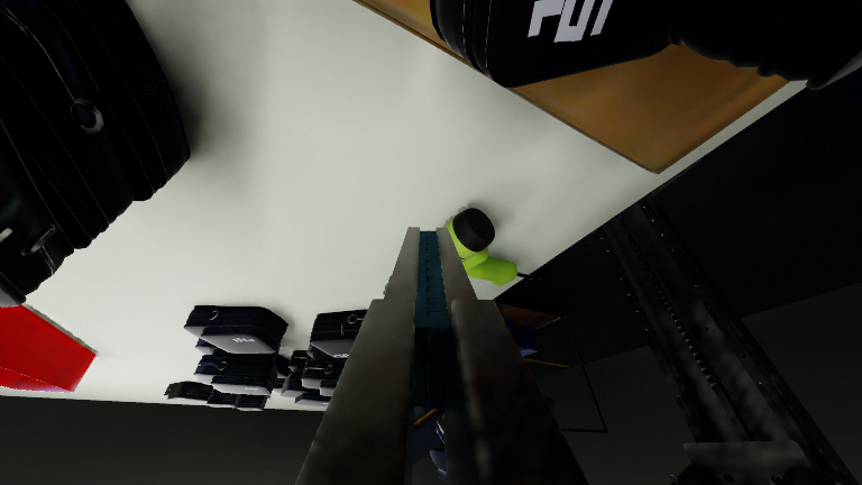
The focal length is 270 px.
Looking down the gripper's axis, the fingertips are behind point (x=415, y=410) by 6.5 inches.
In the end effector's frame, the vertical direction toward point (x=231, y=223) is down.
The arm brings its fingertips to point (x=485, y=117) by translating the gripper 2.4 inches right, 2.2 inches up and 8.6 inches forward.
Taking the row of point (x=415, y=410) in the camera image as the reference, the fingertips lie above it.
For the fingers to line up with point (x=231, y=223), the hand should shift 11.1 inches left.
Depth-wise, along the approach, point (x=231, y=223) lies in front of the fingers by 12.2 inches.
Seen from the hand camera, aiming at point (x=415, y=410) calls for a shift down.
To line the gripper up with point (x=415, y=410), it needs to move 0.5 inches left.
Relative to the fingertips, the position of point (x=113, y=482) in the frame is lower.
